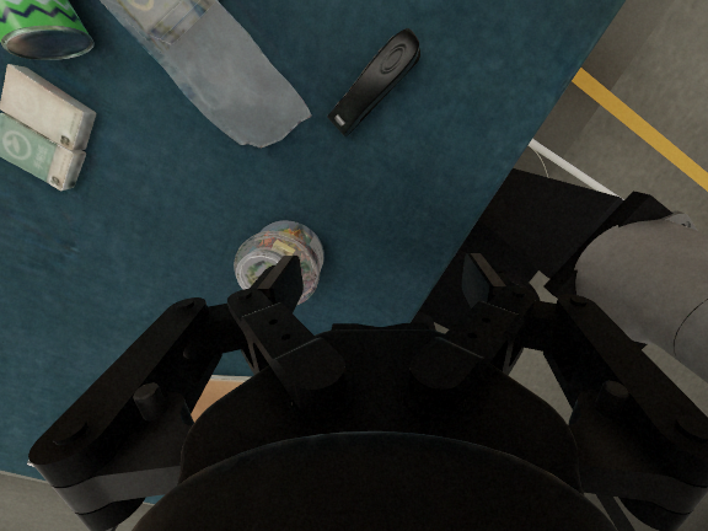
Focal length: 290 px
From the camera, the clear plastic pack at (223,55) is more distant than the point at (101,395) by 9.2 inches.
Of the black stapler at (344,118) and the clear plastic jar at (320,252), the lower depth value goes to the black stapler.
The point at (385,58) has a depth from the camera of 10.9 inches.
Depth-wise, the point at (204,450) exceeds the point at (321,459) by 1.2 inches.
Comparing how far the point at (103,387) and the point at (476,243) are from the camera, the nearer is the point at (103,387).
The estimated distance from the clear plastic jar at (320,252) to the point at (177,361) is 12.1 inches.
In this image, the depth of the point at (177,361) is roughly 3.6 inches.
The estimated distance from the black stapler at (344,118) to the point at (476,243) is 34.1 inches.
